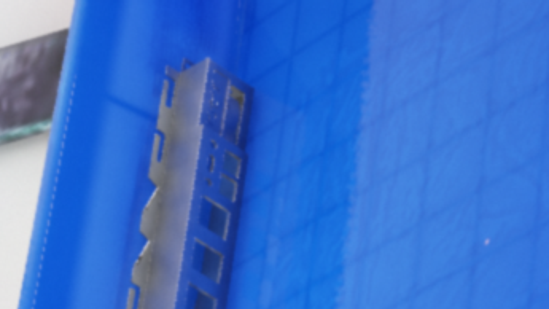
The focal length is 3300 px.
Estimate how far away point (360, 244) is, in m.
1.214
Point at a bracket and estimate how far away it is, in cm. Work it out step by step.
Position in the image: (175, 196)
Endpoints: (146, 205), (238, 220)
Apparent size = √((238 − 146)² + (220 − 205)²) = 93 px
Physical size ≈ 3.6 cm
Depth = focal length × physical size ÷ apparent size = 3300 × 3.6 ÷ 93 = 127.7 cm
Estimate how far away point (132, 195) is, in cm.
129.6
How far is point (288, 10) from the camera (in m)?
1.336
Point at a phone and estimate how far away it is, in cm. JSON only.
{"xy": [10, 77], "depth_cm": 207.5}
